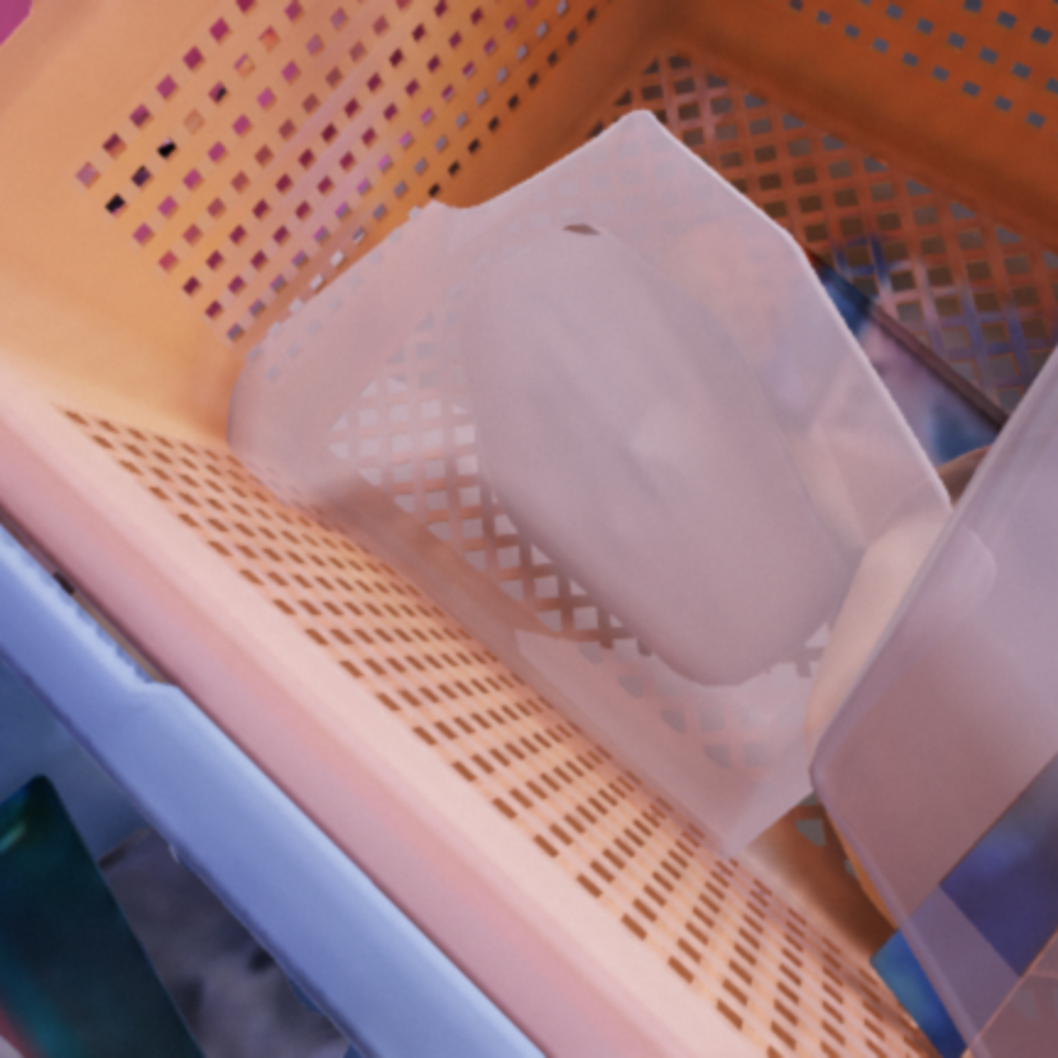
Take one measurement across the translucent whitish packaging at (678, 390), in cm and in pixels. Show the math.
Real size ≈ 13.9 cm
Edges: (475, 640), (798, 243)
Size in pixels = √((798 − 475)² + (640 − 243)²) = 512 px
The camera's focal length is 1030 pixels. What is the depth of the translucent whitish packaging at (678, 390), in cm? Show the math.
Depth = focal length × real size ÷ size in pixels = 1030 × 13.9 ÷ 512 = 28.0 cm
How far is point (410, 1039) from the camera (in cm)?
14.8
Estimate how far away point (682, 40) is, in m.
0.329
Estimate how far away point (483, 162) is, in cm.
31.9
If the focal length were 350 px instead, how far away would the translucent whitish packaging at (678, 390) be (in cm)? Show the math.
Depth = focal length × real size ÷ size in pixels = 350 × 13.9 ÷ 512 = 9.5 cm
